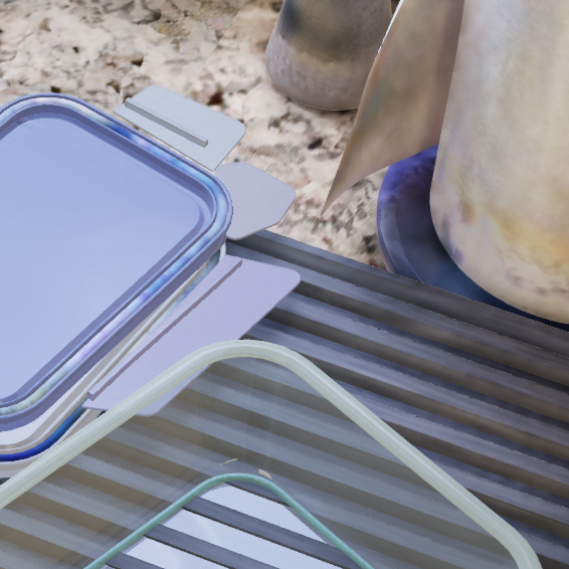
[request] So how far away from us is the glass dish at pixel [128, 464] in this picture? No need to be exact.
[reply] It's about 40 inches away.
[request] Say how far the point at [520, 394] is from the glass dish at pixel [128, 464]. No need to be exact.
[reply] 7 inches or so.
[request] Depth reading at the point at [268, 335]? No need to be exact.
[reply] Looks like 43 inches.
[request] Report the depth value at the point at [453, 316]. No need to be exact.
[reply] Depth: 44 inches.
[request] the depth at the point at [550, 242]? No need to be exact.
[reply] I'd estimate 43 inches.
[request] How much distance separates the camera from the point at [226, 216]? No need to be exact.
[reply] Looks like 44 inches.
[request] Where along the depth axis is the point at [429, 257], counting from the camera? No need to be exact.
[reply] About 46 inches.
